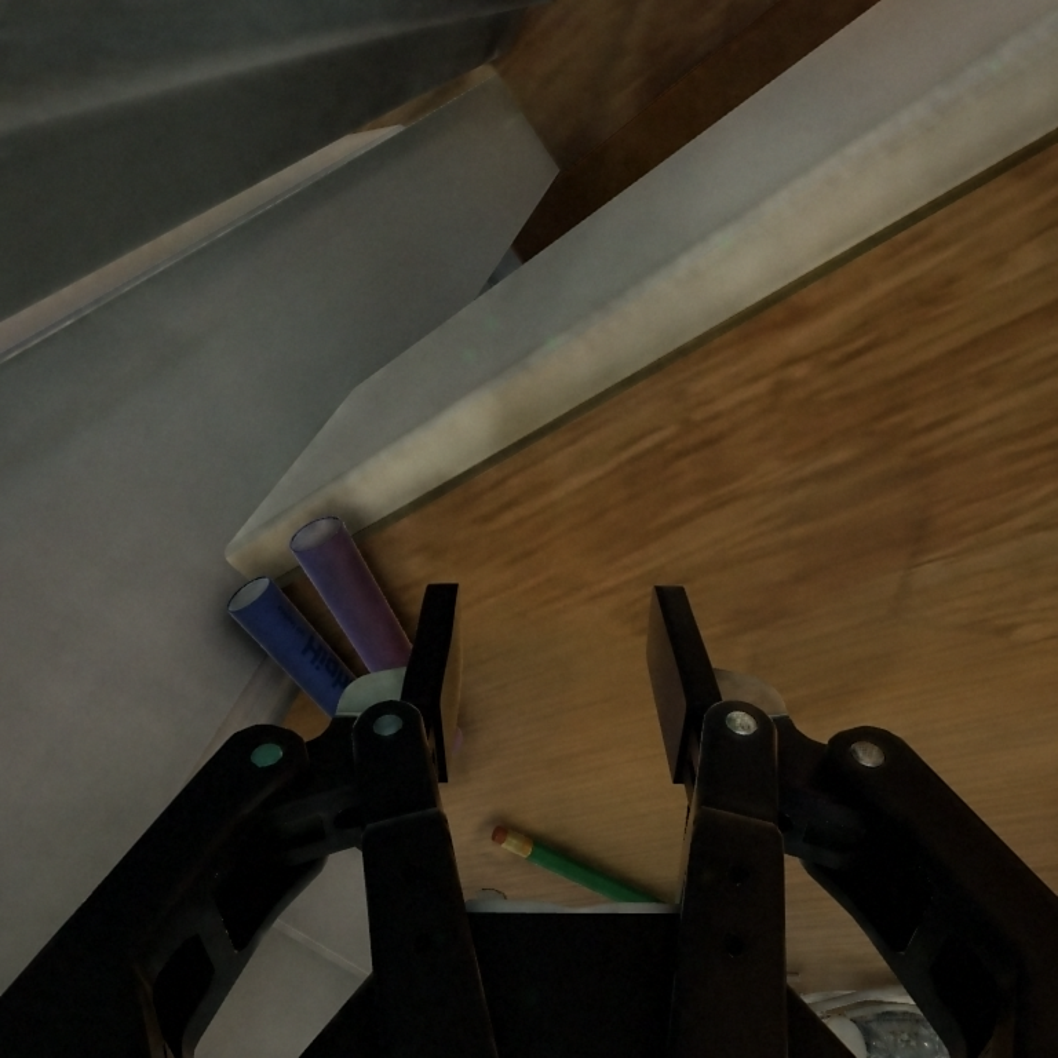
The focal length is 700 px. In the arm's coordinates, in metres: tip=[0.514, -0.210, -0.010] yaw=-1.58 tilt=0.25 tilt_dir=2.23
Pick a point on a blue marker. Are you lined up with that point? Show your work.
Blue marker: at (280, 613)
Going straight down, the gripper lands at: (586, 473)
Gap right in the picture ≈ -0.107 m
Gap up in the picture ≈ -0.069 m
Picture right, in the arm's axes = (cos(yaw), sin(yaw)) = (cos(-1.58), sin(-1.58)) = (-0.009, -1.000)
Picture up, in the arm's axes = (-sin(yaw), cos(yaw)) = (1.000, -0.009)
Move = gap right · picture right + gap up · picture up = -0.107 · (-0.009, -1.000) + (-0.069) · (1.000, -0.009) = (-0.068, 0.108) m
Goal = tip + move = (0.514, -0.210) + (-0.068, 0.108) = (0.446, -0.102) m
Length of the move = √((-0.068)² + 0.108²) = 0.128 m
Lined up (within 0.02 m)? 0.128 ≥ 0.02, so no
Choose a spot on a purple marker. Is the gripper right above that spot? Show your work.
Purple marker: at (310, 543)
Going straight down, the gripper lands at: (586, 473)
Gap right in the picture ≈ -0.086 m
Gap up in the picture ≈ -0.030 m
Picture right, in the arm's axes = (cos(yaw), sin(yaw)) = (cos(-1.58), sin(-1.58)) = (-0.009, -1.000)
Picture up, in the arm's axes = (-sin(yaw), cos(yaw)) = (1.000, -0.009)
Move = gap right · picture right + gap up · picture up = -0.086 · (-0.009, -1.000) + (-0.030) · (1.000, -0.009) = (-0.029, 0.086) m
Goal = tip + move = (0.514, -0.210) + (-0.029, 0.086) = (0.485, -0.124) m
Length of the move = √((-0.029)² + 0.086²) = 0.091 m
Lined up (within 0.02 m)? 0.091 ≥ 0.02, so no
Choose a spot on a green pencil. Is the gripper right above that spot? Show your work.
Green pencil: at (573, 872)
Going straight down, the gripper lands at: (586, 473)
Gap right in the picture ≈ 0.007 m
Gap up in the picture ≈ -0.236 m
Picture right, in the arm's axes = (cos(yaw), sin(yaw)) = (cos(-1.58), sin(-1.58)) = (-0.009, -1.000)
Picture up, in the arm's axes = (-sin(yaw), cos(yaw)) = (1.000, -0.009)
Move = gap right · picture right + gap up · picture up = 0.007 · (-0.009, -1.000) + (-0.236) · (1.000, -0.009) = (-0.236, -0.005) m
Goal = tip + move = (0.514, -0.210) + (-0.236, -0.005) = (0.278, -0.215) m
Length of the move = √((-0.236)² + (-0.005)²) = 0.236 m
Lined up (within 0.02 m)? 0.236 ≥ 0.02, so no
